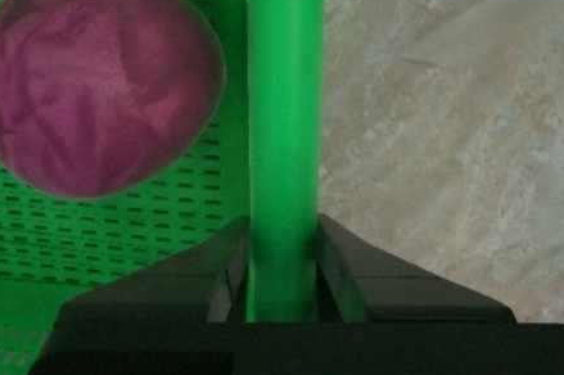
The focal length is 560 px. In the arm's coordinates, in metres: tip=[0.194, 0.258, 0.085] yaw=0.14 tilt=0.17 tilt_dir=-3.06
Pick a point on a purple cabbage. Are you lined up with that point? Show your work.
Purple cabbage: at (79, 104)
Where the gripper would land: (316, 135)
Error right in the image ≈ -0.056 m
Error up in the image ≈ 0.035 m
Image right, in the arm's axes = (cos(yaw), sin(yaw)) = (cos(0.14), sin(0.14)) = (0.990, 0.140)
Image up, in the arm's axes = (-sin(yaw), cos(yaw)) = (-0.140, 0.990)
Move = error right · image right + error up · image up = -0.056 · (0.990, 0.140) + 0.035 · (-0.140, 0.990) = (-0.060, 0.027) m
New position = tip + move = (0.194, 0.258) + (-0.060, 0.027) = (0.134, 0.285) m
Length of the move = √((-0.060)² + 0.027²) = 0.066 m
Lined up (within 0.02 m)? 0.066 ≥ 0.02, so no
